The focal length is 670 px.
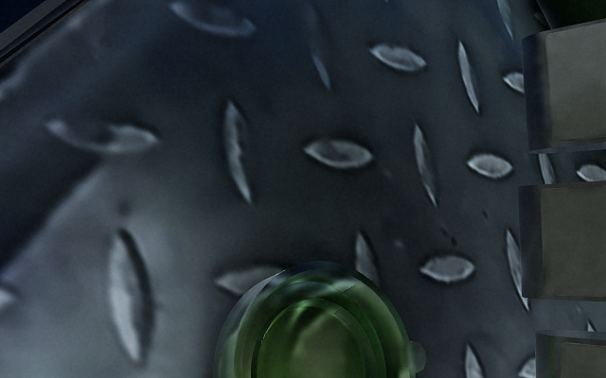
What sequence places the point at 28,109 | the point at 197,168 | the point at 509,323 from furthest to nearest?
1. the point at 509,323
2. the point at 197,168
3. the point at 28,109

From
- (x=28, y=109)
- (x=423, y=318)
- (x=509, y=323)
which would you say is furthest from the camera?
(x=509, y=323)

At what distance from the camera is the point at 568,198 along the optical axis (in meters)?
0.16

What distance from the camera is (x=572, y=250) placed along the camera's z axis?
16.0 centimetres

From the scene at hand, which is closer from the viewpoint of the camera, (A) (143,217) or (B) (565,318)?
(A) (143,217)

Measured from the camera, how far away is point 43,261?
0.421 ft

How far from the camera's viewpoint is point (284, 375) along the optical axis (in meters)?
0.15

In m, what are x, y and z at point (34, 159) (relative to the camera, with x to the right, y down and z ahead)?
(-0.053, -0.006, 0.132)

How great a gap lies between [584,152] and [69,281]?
0.698 ft

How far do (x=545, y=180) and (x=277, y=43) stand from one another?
0.12 metres

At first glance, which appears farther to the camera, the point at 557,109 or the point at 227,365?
the point at 557,109

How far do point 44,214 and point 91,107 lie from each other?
1.03 inches

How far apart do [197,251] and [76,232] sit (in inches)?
1.07

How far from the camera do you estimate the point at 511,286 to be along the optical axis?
0.22m

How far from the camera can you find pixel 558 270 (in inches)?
6.38

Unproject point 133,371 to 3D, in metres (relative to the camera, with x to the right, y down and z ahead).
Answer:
(-0.034, 0.036, 0.133)

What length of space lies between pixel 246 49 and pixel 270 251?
5.3cm

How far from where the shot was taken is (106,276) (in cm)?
13.5

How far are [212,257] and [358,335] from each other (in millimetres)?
42

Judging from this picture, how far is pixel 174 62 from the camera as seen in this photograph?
159mm

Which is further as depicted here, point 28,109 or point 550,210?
point 550,210

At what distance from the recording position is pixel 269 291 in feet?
0.47

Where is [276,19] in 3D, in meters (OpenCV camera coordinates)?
(-0.007, -0.046, 0.183)
